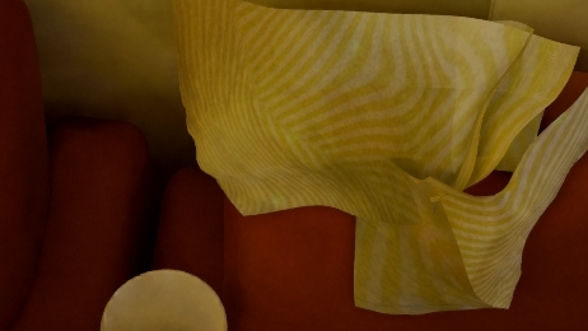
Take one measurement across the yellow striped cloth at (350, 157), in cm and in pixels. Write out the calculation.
True size ≈ 24.9 cm
Opposite edges: (194, 142), (565, 178)
Apparent size = √((565 − 194)² + (178 − 142)²) = 373 px
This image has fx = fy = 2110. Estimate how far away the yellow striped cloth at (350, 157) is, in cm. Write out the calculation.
Depth = focal length × true size / apparent size = 2110 × 24.9 / 373 = 140.9 cm
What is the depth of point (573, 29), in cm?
144.1
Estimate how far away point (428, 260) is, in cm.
139.5
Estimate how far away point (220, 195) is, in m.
1.644
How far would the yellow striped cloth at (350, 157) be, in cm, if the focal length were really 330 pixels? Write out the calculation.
Depth = focal length × true size / apparent size = 330 × 24.9 / 373 = 22.0 cm
